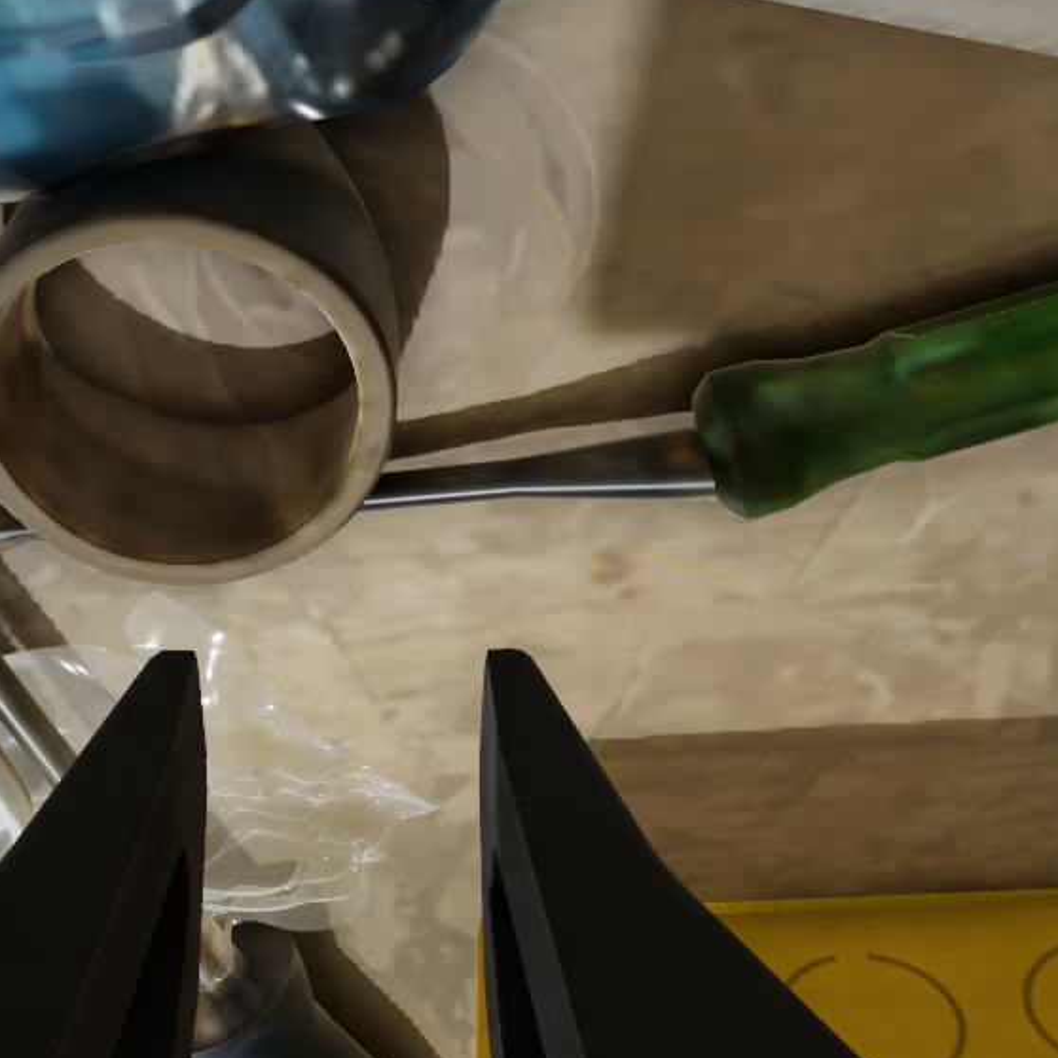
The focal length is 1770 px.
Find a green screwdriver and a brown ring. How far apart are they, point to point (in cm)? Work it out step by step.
Green screwdriver: pixel (766, 431), depth ≈ 17.8 cm
Brown ring: pixel (243, 518), depth ≈ 18.5 cm
Gap in the image plane ≈ 5.4 cm
Depth gap = 18.5 − 17.8 = 0.7 cm
Straight-line distance = √(gap in the image plane² + depth gap²) = √(5.4² + 0.7²) = 5.4 cm
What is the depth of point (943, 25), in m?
0.11
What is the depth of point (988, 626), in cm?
21.3
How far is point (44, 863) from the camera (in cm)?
10.1
